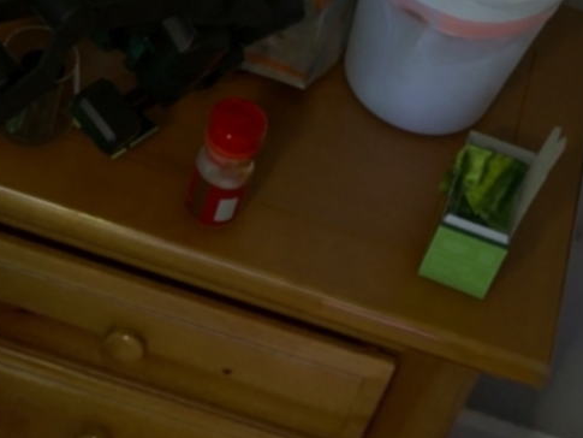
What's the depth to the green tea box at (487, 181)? 2.09 m
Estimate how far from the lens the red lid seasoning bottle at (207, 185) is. 2.03 m
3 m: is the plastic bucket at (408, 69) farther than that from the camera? No
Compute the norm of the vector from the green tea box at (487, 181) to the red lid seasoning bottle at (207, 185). 0.27 m
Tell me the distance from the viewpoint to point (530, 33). 2.11 m
